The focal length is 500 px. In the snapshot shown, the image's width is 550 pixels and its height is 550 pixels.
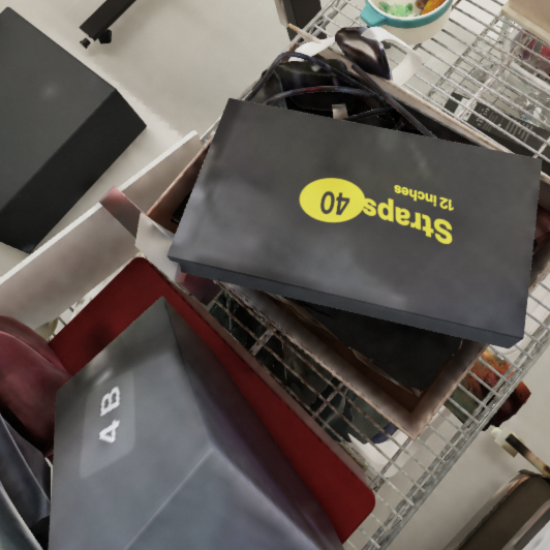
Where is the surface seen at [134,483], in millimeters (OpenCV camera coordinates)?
(-83, 124, 307)

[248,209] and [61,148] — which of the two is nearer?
[248,209]

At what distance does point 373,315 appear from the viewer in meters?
0.379

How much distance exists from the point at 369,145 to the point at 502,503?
0.918m

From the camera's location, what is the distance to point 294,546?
32.9 cm

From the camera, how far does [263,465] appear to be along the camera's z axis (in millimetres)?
369

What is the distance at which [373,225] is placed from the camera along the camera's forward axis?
1.245 feet

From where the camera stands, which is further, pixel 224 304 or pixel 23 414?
pixel 224 304

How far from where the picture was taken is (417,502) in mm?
558

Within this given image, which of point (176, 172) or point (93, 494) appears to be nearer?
point (93, 494)

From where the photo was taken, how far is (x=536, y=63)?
1.197 m

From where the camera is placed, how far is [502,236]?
1.202 ft

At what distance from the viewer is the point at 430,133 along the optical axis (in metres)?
0.456

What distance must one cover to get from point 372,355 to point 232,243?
0.544 feet

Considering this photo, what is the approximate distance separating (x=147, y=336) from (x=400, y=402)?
1.037 feet

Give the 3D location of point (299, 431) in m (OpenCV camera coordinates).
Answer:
(0.023, 0.143, 0.459)

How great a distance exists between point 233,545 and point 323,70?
0.410 m

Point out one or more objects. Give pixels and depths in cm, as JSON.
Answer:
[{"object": "dark box", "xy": [154, 450], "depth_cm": 32.1}, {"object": "black package", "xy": [331, 179], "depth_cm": 39.8}, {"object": "black cables", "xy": [400, 118], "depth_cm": 47.2}]
